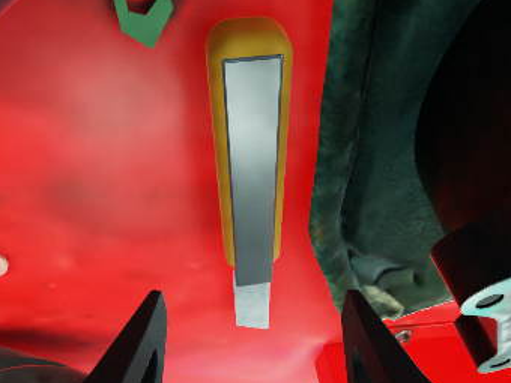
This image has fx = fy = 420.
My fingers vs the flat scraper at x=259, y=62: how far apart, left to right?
0.1 cm right
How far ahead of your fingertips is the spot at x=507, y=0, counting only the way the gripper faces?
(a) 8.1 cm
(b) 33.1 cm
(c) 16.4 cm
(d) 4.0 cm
d
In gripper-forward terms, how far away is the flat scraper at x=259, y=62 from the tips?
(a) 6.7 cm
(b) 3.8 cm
b
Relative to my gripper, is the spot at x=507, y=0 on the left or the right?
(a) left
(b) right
b
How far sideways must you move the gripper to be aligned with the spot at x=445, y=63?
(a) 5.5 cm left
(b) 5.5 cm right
b
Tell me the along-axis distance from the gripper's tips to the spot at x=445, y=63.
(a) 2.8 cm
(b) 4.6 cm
b
